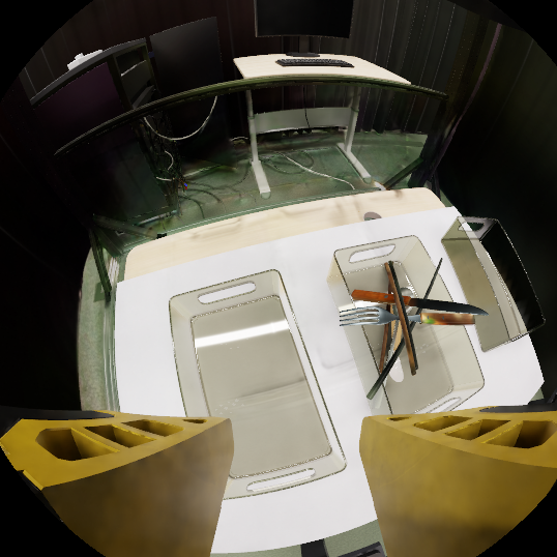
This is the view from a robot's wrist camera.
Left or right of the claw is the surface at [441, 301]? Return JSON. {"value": "right"}
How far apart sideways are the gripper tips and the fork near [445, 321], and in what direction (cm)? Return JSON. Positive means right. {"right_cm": 19.7}
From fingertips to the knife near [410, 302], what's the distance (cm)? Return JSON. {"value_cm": 27.1}
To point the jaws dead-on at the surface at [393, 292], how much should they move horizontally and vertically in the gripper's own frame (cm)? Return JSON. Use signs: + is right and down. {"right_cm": 13.9, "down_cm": -3.8}
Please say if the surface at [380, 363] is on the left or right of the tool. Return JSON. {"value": "right"}
